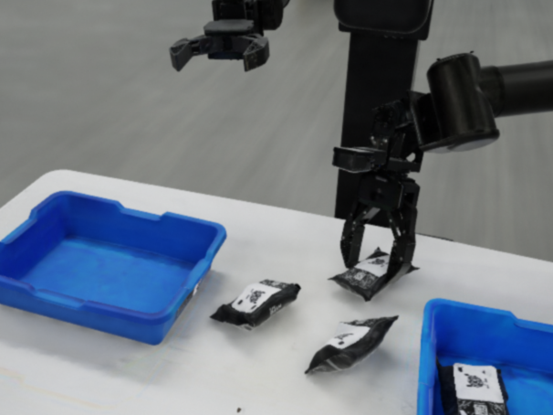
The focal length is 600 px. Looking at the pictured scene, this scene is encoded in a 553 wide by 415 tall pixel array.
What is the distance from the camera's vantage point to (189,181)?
8.875 feet

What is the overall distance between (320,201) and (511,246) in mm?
791

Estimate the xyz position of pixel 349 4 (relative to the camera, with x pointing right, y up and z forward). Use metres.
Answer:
(0.136, 0.381, 1.128)

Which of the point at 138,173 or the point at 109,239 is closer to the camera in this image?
the point at 109,239

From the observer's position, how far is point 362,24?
45.24 inches

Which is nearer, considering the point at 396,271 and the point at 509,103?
the point at 509,103

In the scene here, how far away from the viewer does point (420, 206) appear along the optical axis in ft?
8.496

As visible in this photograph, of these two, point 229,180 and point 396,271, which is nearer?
point 396,271

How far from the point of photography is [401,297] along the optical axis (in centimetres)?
94.5

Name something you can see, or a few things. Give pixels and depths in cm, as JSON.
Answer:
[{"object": "black packet", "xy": [359, 283], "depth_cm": 91.4}, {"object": "empty blue bin", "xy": [78, 252], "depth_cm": 100.9}]

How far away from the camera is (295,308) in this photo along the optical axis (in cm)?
91.5

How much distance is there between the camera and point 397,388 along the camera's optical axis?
79.2 centimetres

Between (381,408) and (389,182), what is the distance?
0.323 m

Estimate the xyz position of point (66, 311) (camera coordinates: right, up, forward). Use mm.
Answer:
(-294, -145, 843)

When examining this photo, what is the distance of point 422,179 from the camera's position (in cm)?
278.3

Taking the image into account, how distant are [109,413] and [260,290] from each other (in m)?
0.263

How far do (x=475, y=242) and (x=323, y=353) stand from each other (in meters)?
1.747

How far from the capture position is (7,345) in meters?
0.834
